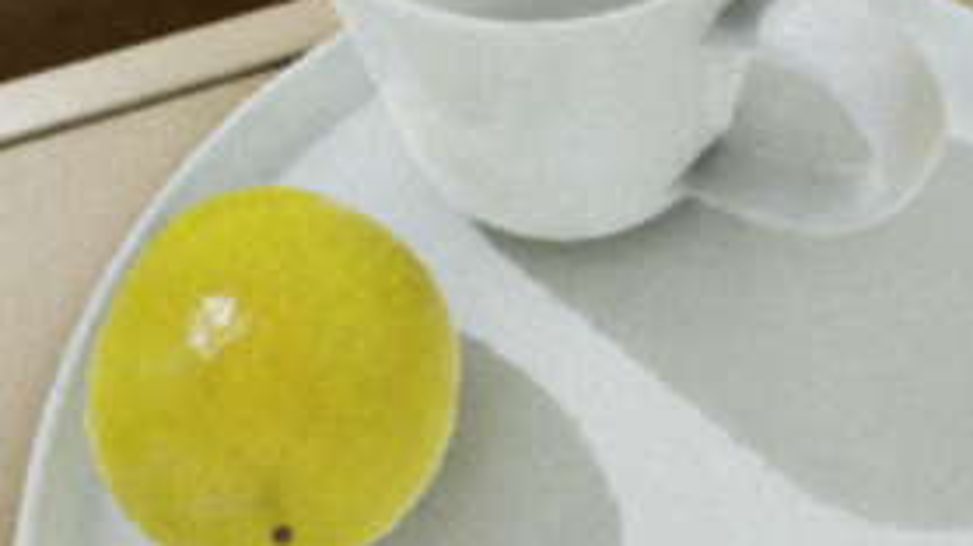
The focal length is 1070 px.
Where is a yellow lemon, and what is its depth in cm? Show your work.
Position in the image: (243, 327)
Edge pixels: (105, 316), (440, 460)
Span in the image = sqrt((440 - 105)**2 + (460 - 316)**2) = 365 px
Actual span ~ 6.5 cm
Distance = focal length * actual span / span in the image = 1070 * 6.5 / 365 = 19.1 cm
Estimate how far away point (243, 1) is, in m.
0.399
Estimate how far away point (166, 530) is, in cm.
17.6
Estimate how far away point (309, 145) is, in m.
0.267
